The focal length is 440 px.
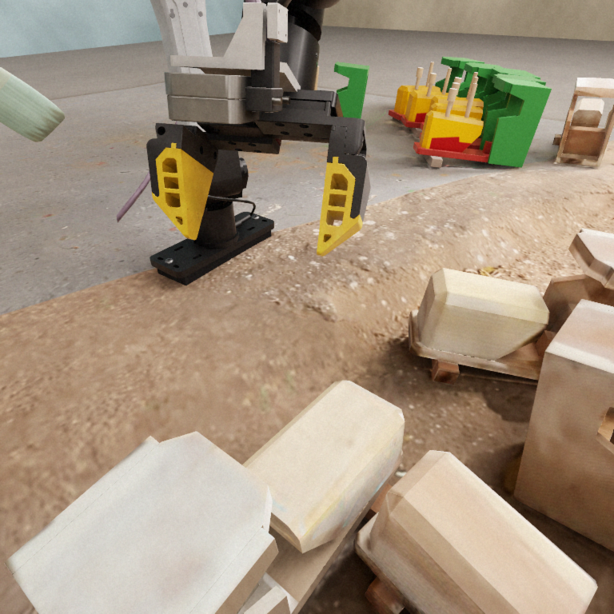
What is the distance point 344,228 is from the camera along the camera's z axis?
0.295m

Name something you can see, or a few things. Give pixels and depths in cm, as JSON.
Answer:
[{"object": "painted toy vehicle", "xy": [528, 109], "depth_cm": 95.2}, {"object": "paintbrush", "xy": [33, 105], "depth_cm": 22.0}]

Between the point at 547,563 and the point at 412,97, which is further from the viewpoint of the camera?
the point at 412,97

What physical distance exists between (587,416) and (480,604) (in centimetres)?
15.7

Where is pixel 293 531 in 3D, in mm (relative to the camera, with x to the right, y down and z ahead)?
(-8, 143, 284)

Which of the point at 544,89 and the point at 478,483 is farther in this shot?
the point at 544,89

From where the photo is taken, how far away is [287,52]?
0.289 m

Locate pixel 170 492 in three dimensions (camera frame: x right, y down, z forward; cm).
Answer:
(-7.0, 9.5, 22.9)

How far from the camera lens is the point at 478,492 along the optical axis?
29.6cm

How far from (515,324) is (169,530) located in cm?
41.4

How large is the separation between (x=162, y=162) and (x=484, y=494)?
0.312 m

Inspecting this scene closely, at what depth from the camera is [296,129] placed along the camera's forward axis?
11.45 inches

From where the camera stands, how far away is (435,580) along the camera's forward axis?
27.9 cm

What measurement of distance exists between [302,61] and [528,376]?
43.0 cm

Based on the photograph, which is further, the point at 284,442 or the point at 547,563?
the point at 284,442

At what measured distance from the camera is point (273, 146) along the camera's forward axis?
334 millimetres

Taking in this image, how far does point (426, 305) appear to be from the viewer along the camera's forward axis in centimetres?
53.1

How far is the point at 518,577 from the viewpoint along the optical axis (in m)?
0.261
